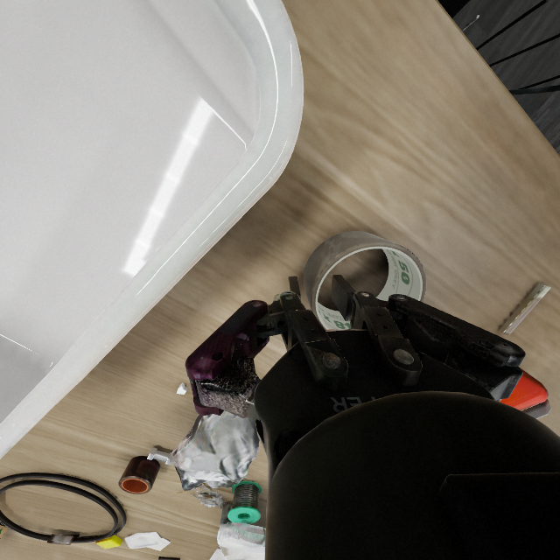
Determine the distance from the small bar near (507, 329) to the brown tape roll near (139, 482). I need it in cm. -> I'd say 50.8 cm.
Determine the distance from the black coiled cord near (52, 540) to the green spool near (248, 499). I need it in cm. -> I'd say 37.8 cm.
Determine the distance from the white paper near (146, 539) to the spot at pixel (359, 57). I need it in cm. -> I'd say 75.1 cm.
